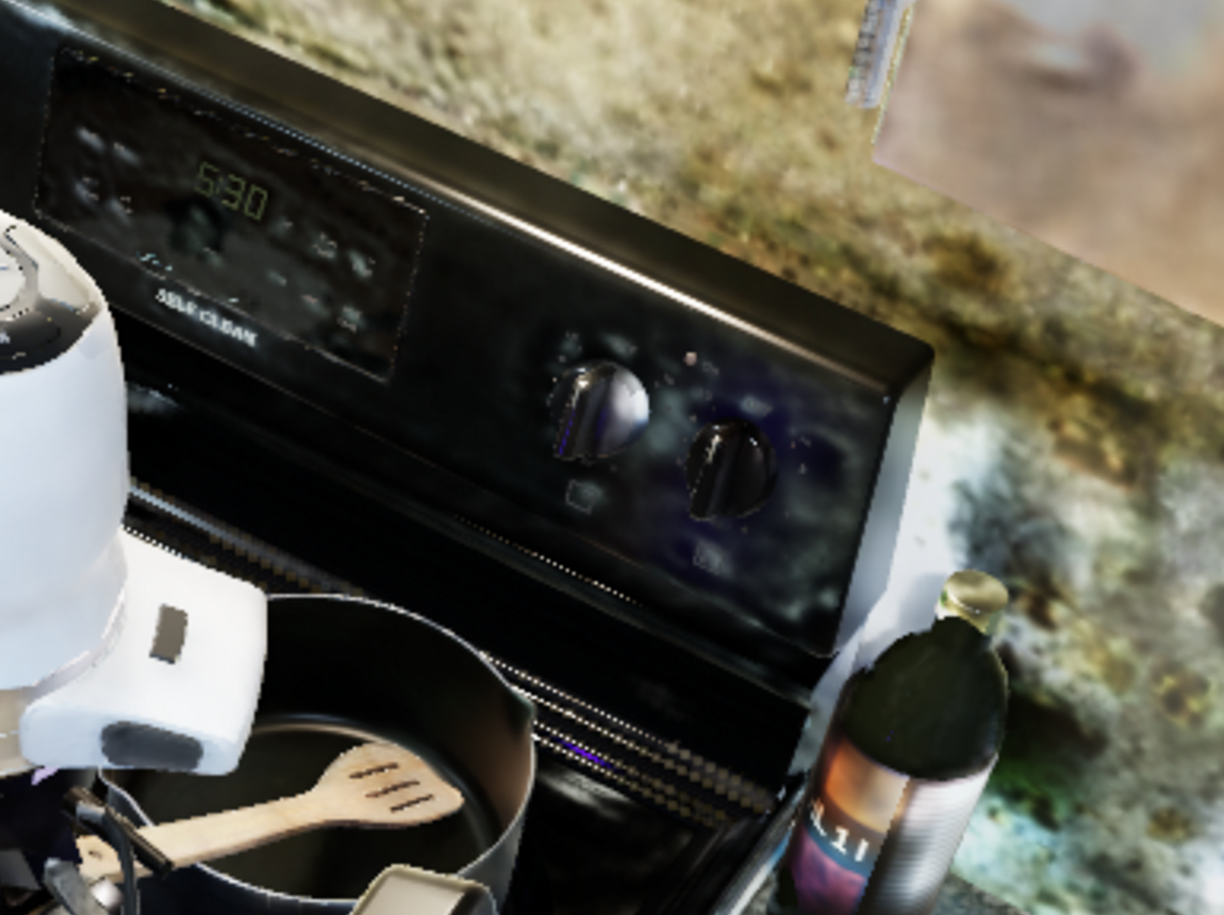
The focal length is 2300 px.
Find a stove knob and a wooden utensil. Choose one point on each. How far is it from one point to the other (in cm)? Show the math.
Stove knob: pixel (726, 449), depth ≈ 108.5 cm
Wooden utensil: pixel (211, 837), depth ≈ 104.6 cm
Offset across the image ≈ 29.9 cm
Depth offset = 108.5 - 104.6 = 3.9 cm
Total distance = √(offset across the image² + depth offset²) = √(29.9² + 3.9²) = 30.2 cm
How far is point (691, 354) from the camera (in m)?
1.105
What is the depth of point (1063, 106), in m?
0.686
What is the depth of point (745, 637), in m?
1.212
